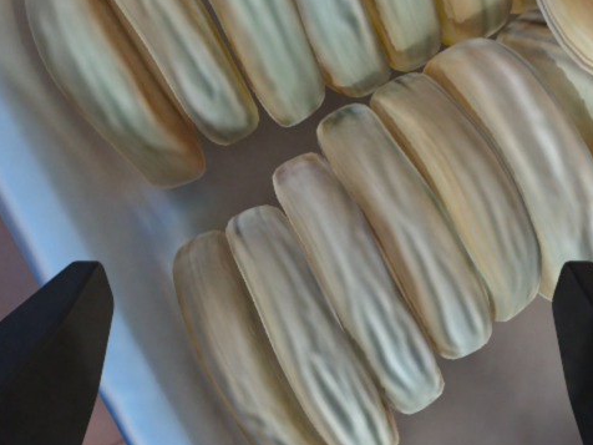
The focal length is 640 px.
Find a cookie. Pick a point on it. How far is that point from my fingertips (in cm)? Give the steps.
Where the fingertips would meet: pixel (333, 284), depth ≈ 10.3 cm
Cookie: pixel (384, 308), depth ≈ 19.5 cm
Forward = object depth - fingertip depth = 19.5 - 10.3 = 9.2 cm
Right of the fingertips ≈ 1.5 cm
Down from the fingertips ≈ 1.5 cm
Distance = sqrt(forward^2 + right^2 + down^2) = sqrt(9.2^2 + 1.5^2 + 1.5^2) = 9.4 cm
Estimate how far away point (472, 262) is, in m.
0.20
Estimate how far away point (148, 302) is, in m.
0.20
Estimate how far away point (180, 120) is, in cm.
22.6
